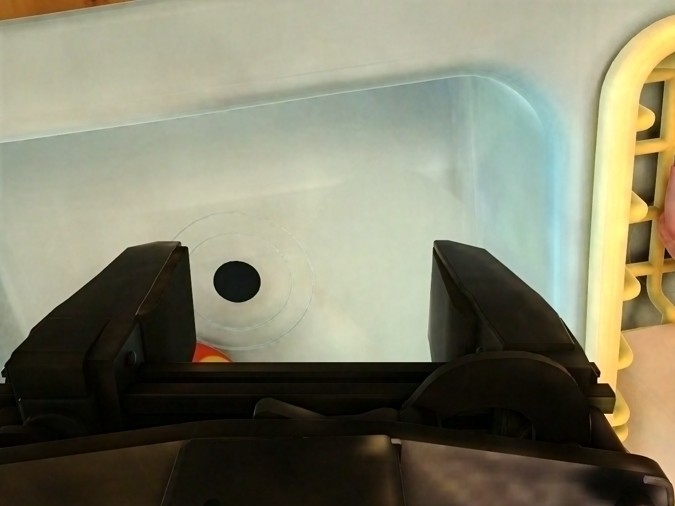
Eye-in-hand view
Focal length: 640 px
How far away from the viewer does the spot at pixel [384, 194] sit (inches)? Around 9.4 inches.
What's the depth of the spot at pixel [396, 354] in this frame (inches)? Around 10.6 inches.
How far is it from the spot at pixel [376, 321] over to the spot at pixel [396, 354] (inches)? Around 0.7 inches.
At what distance from the camera does the spot at pixel [181, 428] appear (inches)? Around 3.3 inches.
The spot at pixel [96, 49] — depth (inches)? Around 6.2 inches.
Guess how far the spot at pixel [119, 318] is from the lens. (in inches) Around 4.2 inches.
Please estimate how far the spot at pixel [119, 318] lies from the spot at pixel [131, 183]. (in inches) Around 5.1 inches.
The spot at pixel [131, 183] is how far from the camera (inches)? Around 9.0 inches.
